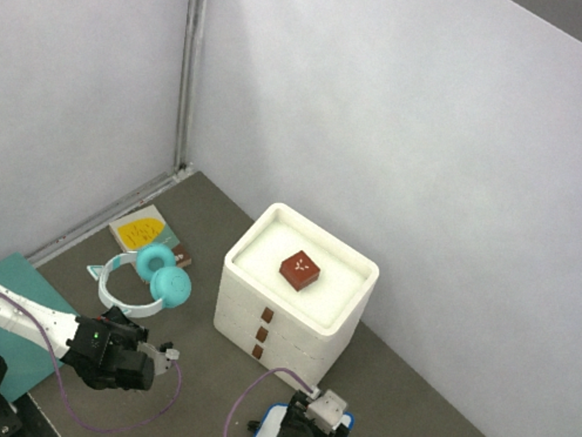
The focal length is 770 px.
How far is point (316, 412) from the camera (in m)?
1.253
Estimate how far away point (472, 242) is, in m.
1.431
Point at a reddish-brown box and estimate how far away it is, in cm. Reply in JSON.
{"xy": [305, 269], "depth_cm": 157.0}
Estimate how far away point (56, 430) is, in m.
1.584
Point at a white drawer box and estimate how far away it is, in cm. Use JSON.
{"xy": [319, 310], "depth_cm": 155.1}
